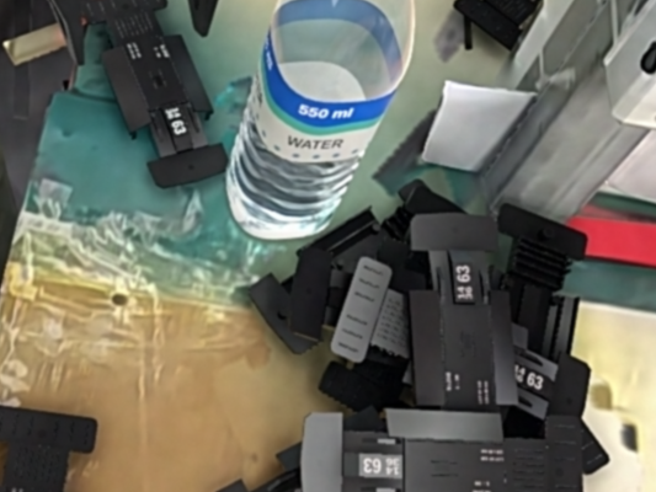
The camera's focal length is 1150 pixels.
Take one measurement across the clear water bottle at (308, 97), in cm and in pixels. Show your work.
Real span ≈ 6.0 cm
Edges: (254, 75), (377, 126)
Span in the image = √((377 − 254)² + (126 − 75)²) = 133 px
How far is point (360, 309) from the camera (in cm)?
54.3
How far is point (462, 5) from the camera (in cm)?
69.2
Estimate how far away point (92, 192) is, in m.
0.613
